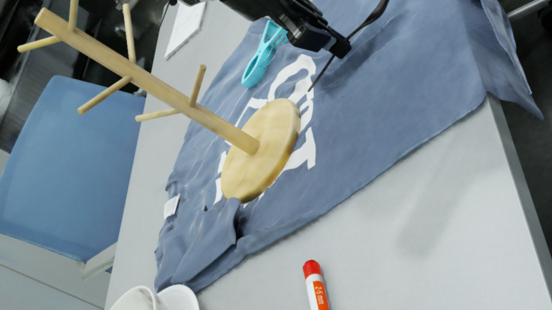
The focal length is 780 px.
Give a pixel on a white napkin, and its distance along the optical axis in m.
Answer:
[184, 29], 1.684 m

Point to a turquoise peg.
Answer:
(268,50)

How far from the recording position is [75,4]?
0.90m

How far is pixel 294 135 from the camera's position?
3.353 feet

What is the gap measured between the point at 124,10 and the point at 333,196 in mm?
380

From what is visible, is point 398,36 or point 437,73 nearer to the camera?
point 437,73

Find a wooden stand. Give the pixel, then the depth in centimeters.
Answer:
(257,147), 107.1 centimeters

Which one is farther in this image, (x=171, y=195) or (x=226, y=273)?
(x=171, y=195)

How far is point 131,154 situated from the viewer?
187.3cm

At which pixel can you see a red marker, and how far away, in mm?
(316,282), 803 mm

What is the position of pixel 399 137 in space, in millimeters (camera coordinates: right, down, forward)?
(133, -18, 835)

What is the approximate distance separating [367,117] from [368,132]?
2.5cm

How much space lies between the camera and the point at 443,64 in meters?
0.84

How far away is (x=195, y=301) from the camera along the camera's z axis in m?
0.97

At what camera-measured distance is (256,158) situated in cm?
106.2

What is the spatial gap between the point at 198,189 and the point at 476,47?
53.3cm

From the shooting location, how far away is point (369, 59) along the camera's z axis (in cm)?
96.7

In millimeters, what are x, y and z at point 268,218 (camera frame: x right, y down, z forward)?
(-9, 81, 979)

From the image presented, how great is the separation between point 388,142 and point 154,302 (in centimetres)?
34.4

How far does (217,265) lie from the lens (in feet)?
3.37

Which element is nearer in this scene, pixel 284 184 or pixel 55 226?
pixel 284 184

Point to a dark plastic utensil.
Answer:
[379,10]
